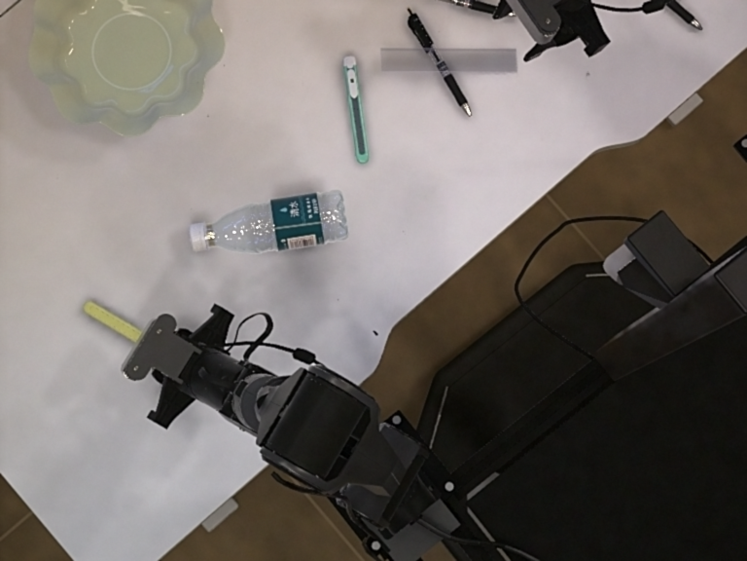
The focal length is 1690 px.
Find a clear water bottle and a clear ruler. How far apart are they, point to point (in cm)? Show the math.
Clear water bottle: pixel (283, 234), depth ≈ 188.2 cm
Clear ruler: pixel (456, 63), depth ≈ 195.6 cm
Difference in the image plane ≈ 28.0 cm
Depth difference = 195.6 - 188.2 = 7.4 cm
Total distance = sqrt(difference in the image plane^2 + depth difference^2) = sqrt(28.0^2 + 7.4^2) = 29.0 cm
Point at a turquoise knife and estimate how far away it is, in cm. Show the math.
Location: (348, 67)
Opposite edges: (348, 56), (363, 163)
Size in pixels = sqrt((363 - 348)^2 + (163 - 56)^2) = 108 px
Real size ≈ 12.6 cm
Distance = focal length * real size / size in pixels = 1690 * 12.6 / 108 = 197.2 cm
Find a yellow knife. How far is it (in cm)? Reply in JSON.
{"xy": [118, 324], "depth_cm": 190.7}
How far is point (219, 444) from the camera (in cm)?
190.6
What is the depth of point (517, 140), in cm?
195.6
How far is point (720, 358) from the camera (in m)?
1.931
